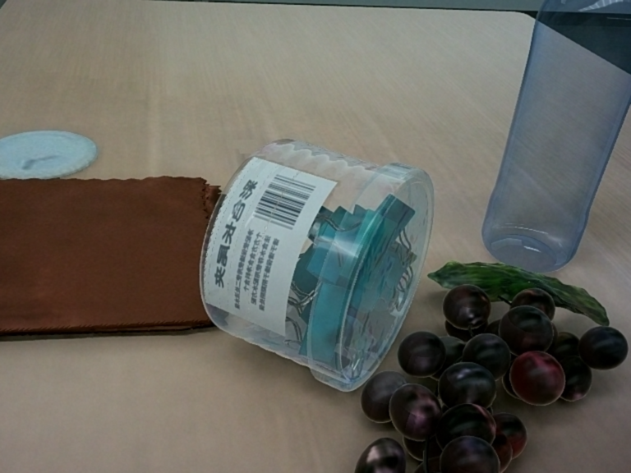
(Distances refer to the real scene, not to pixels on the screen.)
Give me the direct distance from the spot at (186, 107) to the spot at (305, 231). roughly 33.9 centimetres
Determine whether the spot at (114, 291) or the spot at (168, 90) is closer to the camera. the spot at (114, 291)
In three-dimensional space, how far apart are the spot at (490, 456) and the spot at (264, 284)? roughly 10.3 centimetres
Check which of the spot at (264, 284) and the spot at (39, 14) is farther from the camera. the spot at (39, 14)
